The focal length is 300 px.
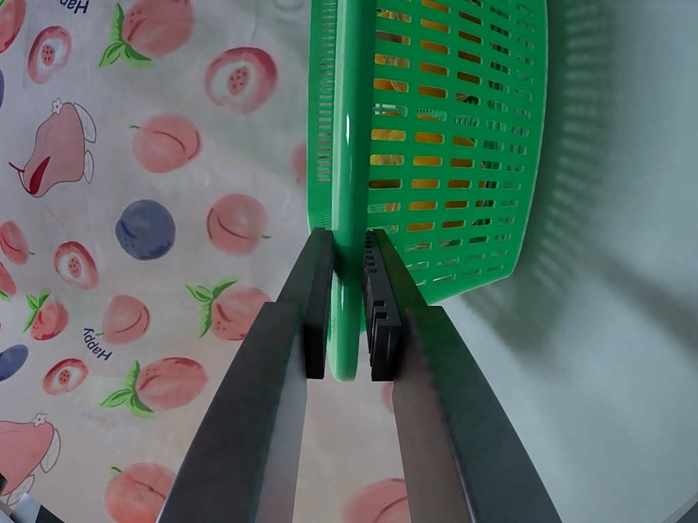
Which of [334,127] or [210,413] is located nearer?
[210,413]

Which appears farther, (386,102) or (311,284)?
(386,102)

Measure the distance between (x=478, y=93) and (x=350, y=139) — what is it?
0.197 feet

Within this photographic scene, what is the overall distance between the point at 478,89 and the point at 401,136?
66 mm

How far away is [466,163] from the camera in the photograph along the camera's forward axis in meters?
0.141

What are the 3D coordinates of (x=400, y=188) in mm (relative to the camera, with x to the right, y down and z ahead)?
(17, -24, 97)

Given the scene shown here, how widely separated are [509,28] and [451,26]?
3.1cm

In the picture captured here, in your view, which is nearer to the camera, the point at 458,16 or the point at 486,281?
the point at 458,16

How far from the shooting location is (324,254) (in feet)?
0.244

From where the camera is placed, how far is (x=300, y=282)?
0.191 feet

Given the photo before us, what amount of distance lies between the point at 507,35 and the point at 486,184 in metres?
0.089

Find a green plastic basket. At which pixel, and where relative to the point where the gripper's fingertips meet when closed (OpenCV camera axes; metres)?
[352, 151], offset (0.001, -0.021, -0.029)

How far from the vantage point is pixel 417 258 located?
112 millimetres

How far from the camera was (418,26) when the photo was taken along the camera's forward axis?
0.074 m

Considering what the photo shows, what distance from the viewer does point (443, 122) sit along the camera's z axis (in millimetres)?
91

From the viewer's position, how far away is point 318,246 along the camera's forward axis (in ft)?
0.257

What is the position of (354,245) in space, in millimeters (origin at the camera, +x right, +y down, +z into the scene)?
(1, -4, 80)

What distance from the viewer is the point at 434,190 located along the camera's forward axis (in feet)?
0.333
